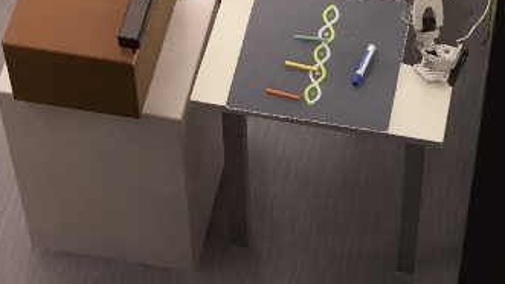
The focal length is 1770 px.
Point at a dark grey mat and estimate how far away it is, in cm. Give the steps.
Position in the image: (319, 9)
Opposite edges: (241, 43), (400, 68)
Span in the image = √((400 − 241)² + (68 − 43)²) = 161 px
Physical span ≈ 38.8 cm
Depth = focal length × physical span / span in the image = 1770 × 38.8 / 161 = 426.6 cm
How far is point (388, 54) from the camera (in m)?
4.257
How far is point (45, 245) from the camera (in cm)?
468.6
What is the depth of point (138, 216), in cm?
450.2
